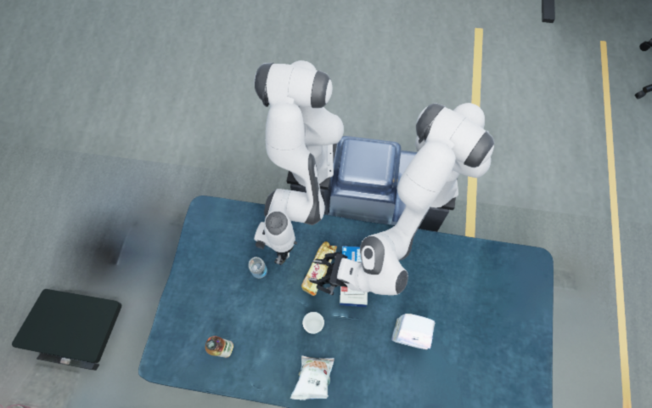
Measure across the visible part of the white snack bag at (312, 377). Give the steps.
Real size ≈ 11.4 cm
Edges: (298, 375), (330, 381)
Apparent size = √((330 - 298)² + (381 - 375)²) = 33 px
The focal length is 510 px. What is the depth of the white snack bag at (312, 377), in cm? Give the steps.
Depth = focal length × real size / apparent size = 510 × 11.4 / 33 = 176.2 cm
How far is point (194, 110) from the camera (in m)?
3.057
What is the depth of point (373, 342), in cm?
182.4
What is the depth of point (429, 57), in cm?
317.0
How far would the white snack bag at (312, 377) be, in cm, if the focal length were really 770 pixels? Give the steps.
Depth = focal length × real size / apparent size = 770 × 11.4 / 33 = 266.0 cm
